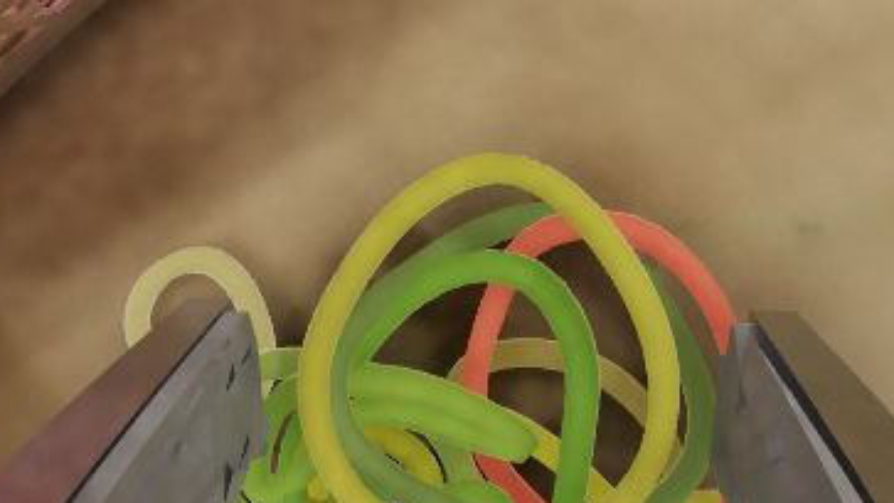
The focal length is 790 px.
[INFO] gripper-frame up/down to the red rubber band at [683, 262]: 1.0 cm up.
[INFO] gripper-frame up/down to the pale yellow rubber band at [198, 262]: 0.8 cm up.
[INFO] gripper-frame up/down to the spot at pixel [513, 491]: 1.6 cm down.
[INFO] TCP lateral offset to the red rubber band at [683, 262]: 1.8 cm to the right.
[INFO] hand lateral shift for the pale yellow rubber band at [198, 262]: 3.0 cm to the left.
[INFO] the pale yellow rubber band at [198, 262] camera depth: 7.7 cm.
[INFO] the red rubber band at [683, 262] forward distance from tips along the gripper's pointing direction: 0.6 cm.
